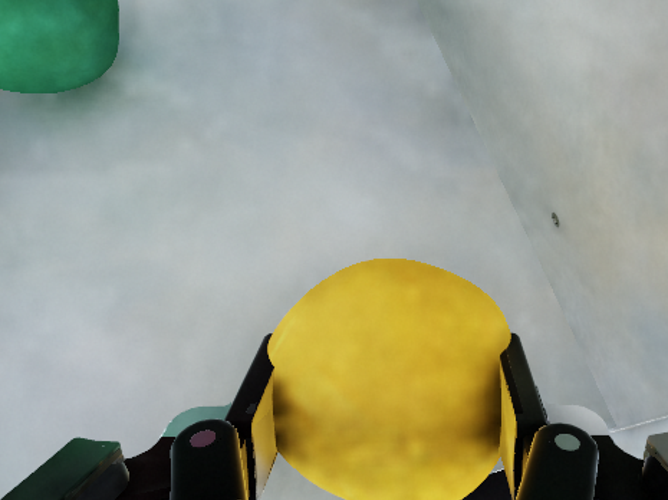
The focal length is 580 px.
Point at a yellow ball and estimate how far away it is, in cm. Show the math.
Location: (352, 388)
Endpoints: (274, 374), (501, 396)
Apparent size = sqrt((501 - 274)^2 + (396 - 374)^2) = 228 px
Real size: about 5.3 cm
Depth = focal length * real size / apparent size = 580 * 5.3 / 228 = 13.5 cm
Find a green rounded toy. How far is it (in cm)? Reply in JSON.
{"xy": [30, 5], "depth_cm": 19.7}
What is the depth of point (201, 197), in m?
0.224
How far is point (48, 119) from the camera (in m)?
0.241
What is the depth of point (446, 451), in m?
0.127
